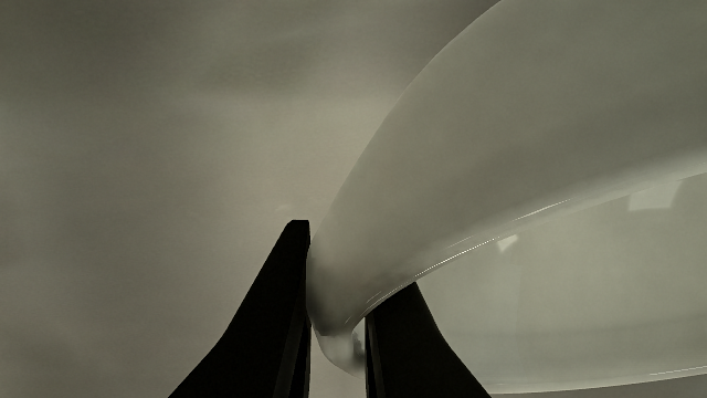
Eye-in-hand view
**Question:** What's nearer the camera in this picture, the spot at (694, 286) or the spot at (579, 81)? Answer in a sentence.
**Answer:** It's the spot at (579, 81).

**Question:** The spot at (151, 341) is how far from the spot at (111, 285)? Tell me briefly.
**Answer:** roughly 10.3 centimeters

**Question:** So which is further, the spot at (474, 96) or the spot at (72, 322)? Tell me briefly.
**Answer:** The spot at (72, 322).

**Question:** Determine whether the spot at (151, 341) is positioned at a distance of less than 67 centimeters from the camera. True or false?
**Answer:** true

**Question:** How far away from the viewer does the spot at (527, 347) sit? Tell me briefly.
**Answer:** Around 16.3 centimeters.

